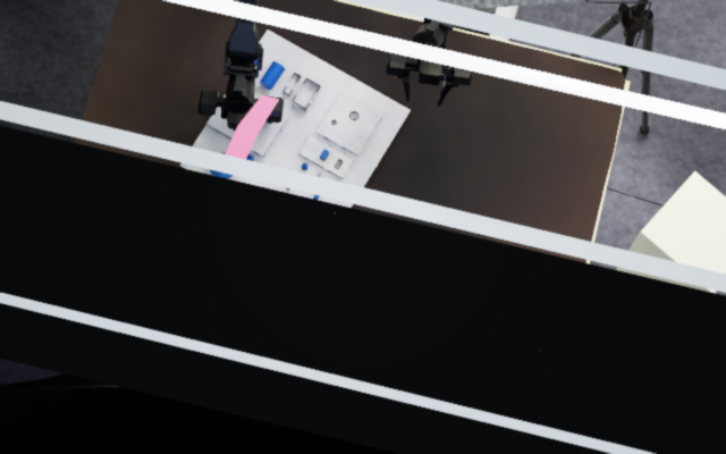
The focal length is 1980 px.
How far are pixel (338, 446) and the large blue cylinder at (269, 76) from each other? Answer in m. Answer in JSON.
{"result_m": 1.15}

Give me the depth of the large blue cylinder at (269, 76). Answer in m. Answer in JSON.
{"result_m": 4.52}

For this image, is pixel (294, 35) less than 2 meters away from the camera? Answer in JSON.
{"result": false}

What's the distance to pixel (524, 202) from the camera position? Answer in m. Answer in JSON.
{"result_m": 4.50}

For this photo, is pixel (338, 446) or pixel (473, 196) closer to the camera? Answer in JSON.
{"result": "pixel (473, 196)"}

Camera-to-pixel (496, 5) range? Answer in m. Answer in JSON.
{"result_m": 3.96}

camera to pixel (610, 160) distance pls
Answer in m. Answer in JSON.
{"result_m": 4.54}

